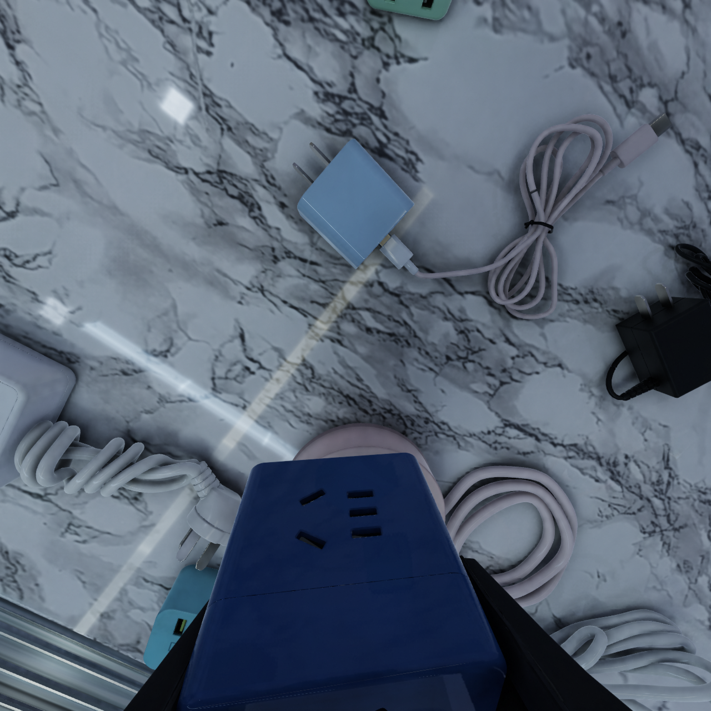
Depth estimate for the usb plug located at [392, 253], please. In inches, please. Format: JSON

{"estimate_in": 6.3}

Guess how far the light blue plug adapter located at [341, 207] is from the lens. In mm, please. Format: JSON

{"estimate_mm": 144}

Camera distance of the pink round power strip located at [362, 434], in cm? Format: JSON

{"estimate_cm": 18.2}

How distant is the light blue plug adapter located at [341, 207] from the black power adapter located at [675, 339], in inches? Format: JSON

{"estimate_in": 7.9}

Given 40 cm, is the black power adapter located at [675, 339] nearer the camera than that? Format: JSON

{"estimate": true}

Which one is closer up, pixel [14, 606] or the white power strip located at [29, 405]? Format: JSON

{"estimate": "white power strip located at [29, 405]"}

